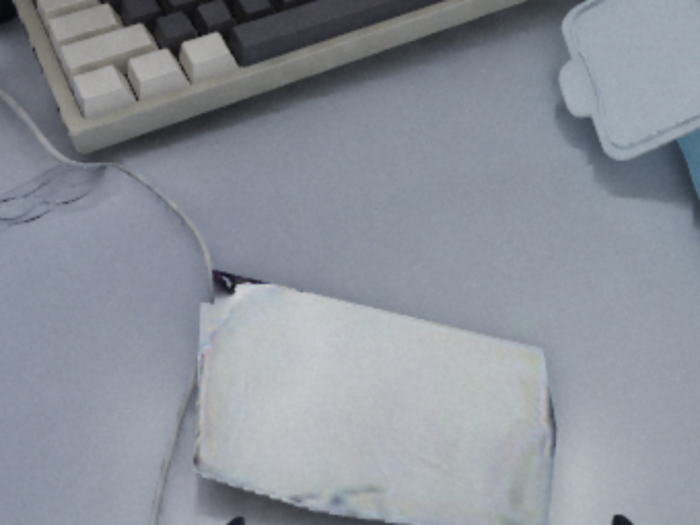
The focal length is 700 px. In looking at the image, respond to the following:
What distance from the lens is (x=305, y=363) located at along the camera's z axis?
0.23 metres

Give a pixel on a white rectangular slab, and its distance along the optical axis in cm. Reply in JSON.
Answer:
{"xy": [299, 423], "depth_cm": 21.9}

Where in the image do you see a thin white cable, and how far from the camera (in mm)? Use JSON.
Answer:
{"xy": [176, 435], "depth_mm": 229}

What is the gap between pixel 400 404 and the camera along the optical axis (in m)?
0.22

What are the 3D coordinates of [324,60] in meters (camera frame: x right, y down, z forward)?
(-0.012, -0.097, 0.336)

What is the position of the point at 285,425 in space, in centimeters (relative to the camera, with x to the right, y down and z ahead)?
(-2.0, 5.0, 21.8)

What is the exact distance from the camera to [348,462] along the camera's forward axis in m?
0.21

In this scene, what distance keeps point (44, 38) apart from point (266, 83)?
0.10 metres

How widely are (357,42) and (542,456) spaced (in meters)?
0.21

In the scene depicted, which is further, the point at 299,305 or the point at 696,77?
the point at 696,77

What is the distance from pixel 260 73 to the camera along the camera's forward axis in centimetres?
32.4

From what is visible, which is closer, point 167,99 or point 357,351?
point 357,351

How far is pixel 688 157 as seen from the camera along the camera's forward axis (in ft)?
0.95

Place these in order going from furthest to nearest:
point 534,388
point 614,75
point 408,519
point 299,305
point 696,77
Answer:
point 614,75 > point 696,77 > point 299,305 > point 534,388 > point 408,519

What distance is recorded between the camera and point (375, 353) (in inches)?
9.33

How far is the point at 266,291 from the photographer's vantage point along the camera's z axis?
252mm

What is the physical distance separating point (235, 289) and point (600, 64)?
192 mm

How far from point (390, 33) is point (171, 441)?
21.7 centimetres

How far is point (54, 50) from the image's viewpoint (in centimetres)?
32.9
